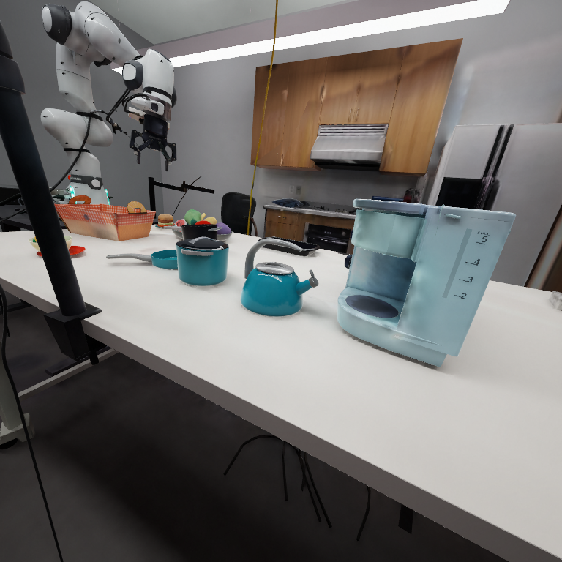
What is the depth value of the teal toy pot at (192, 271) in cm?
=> 49.4
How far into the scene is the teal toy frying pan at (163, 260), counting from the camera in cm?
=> 58.4
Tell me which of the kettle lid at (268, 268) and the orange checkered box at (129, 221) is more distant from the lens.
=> orange checkered box
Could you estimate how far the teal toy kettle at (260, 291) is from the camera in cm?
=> 41.0
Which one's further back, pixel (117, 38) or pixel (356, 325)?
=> pixel (117, 38)
